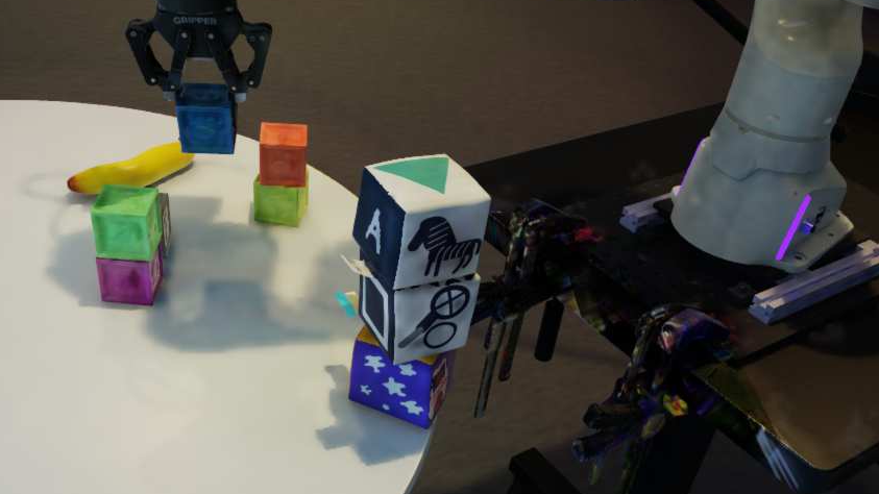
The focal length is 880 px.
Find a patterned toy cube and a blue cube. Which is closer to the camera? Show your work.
Patterned toy cube: at (414, 226), depth ≈ 67.6 cm
Blue cube: at (199, 123), depth ≈ 89.4 cm
Comparison: 67.6 < 89.4
Closer: patterned toy cube
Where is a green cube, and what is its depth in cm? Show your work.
Location: (132, 225)
Edges: (123, 259), (128, 186)
Span in pixels = √((128 − 123)² + (259 − 186)²) = 73 px
Real span ≈ 7.4 cm
Distance from the camera = focal length × real span ÷ span in pixels = 880 × 7.4 ÷ 73 = 89.2 cm
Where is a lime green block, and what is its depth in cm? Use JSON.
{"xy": [285, 207], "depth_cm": 104.4}
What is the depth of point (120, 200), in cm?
87.0
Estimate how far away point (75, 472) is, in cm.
73.7
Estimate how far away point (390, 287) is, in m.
0.711
